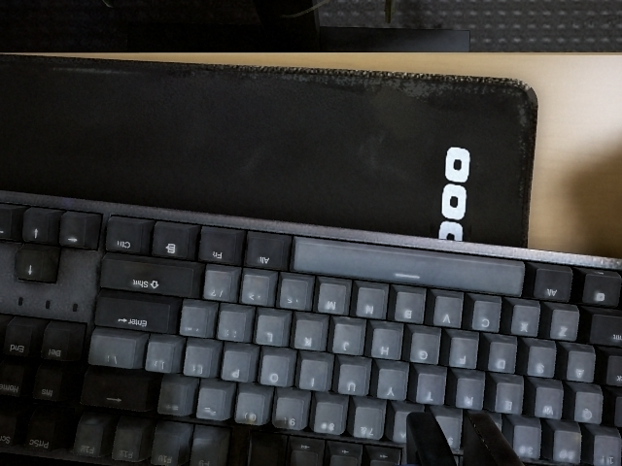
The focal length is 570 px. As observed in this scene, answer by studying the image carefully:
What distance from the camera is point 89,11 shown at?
1121mm

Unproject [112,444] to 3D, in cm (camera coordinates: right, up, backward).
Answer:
(-9.9, -10.5, -29.0)

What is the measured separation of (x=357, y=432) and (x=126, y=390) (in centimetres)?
11.4

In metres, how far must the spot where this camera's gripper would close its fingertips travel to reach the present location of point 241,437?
0.154

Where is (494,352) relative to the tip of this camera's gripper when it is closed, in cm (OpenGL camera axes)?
(5.1, 0.1, -11.8)

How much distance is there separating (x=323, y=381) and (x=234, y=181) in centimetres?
11.7

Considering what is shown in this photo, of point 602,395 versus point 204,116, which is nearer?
point 602,395

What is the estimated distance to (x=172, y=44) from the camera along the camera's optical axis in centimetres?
102.0

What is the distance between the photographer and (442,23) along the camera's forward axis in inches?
42.43

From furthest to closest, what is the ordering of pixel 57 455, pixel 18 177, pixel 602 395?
pixel 18 177, pixel 57 455, pixel 602 395

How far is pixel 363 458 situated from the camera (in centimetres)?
28.4

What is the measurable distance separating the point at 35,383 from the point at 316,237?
0.156 metres

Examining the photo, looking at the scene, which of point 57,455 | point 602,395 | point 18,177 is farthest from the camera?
point 18,177

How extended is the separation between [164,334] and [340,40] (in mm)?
818

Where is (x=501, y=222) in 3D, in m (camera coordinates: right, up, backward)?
(0.103, 0.005, -0.307)

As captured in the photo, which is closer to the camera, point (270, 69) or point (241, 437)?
point (241, 437)

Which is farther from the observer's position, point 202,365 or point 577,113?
point 577,113

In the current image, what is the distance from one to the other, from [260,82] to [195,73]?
0.036 meters

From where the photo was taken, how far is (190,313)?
0.287 meters

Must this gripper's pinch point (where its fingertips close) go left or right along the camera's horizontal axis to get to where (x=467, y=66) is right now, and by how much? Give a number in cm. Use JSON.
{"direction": "right", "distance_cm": 4.8}

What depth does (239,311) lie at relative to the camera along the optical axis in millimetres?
287

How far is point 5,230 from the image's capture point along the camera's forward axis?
0.969ft

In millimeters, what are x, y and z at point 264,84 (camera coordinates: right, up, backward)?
(-25, 81, -316)

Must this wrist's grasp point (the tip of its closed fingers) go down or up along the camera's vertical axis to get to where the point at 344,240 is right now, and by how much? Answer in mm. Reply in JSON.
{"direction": "up", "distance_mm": 56}

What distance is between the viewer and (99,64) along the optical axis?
12.68 inches

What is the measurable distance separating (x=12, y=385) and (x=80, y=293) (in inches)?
2.10

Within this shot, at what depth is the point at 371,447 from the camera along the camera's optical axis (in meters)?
0.285
